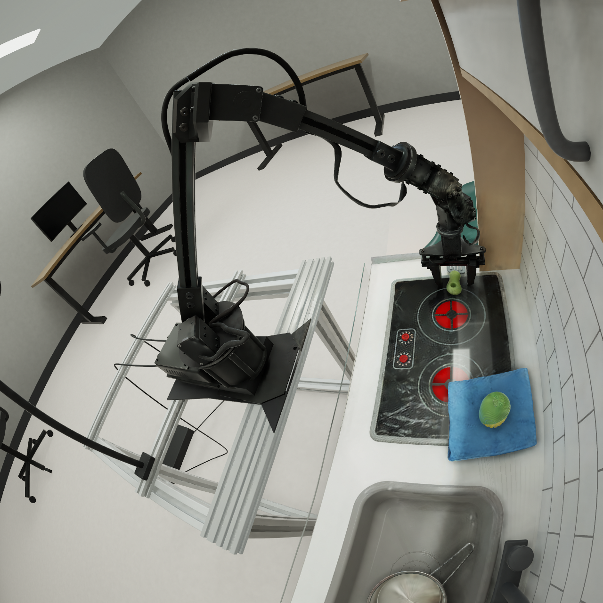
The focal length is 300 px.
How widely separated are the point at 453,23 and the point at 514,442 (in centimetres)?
43.4

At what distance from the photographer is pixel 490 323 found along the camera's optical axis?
366 millimetres

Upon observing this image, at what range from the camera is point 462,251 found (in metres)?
0.377

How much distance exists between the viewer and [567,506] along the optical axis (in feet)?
0.445

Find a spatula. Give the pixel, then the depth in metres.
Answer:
(454,280), 0.427 metres

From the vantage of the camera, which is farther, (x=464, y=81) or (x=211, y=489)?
(x=211, y=489)

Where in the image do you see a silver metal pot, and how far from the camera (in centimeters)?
[395,586], 23.8 centimeters

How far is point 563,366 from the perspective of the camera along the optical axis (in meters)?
0.211

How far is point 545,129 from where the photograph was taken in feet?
0.188

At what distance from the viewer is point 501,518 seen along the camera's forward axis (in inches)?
8.16

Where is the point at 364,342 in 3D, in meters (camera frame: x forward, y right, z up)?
(0.451, 0.098, -0.063)

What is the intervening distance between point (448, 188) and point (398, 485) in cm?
35.3

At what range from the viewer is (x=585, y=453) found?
0.134 meters

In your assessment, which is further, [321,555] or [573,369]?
[321,555]

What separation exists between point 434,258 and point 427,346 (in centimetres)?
12.8

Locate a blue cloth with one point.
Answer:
(470,437)

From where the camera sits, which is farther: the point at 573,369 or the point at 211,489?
the point at 211,489

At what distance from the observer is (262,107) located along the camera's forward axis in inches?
8.47

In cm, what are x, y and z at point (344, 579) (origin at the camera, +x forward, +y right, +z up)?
(23.8, 5.0, -32.7)

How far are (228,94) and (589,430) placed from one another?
0.374m
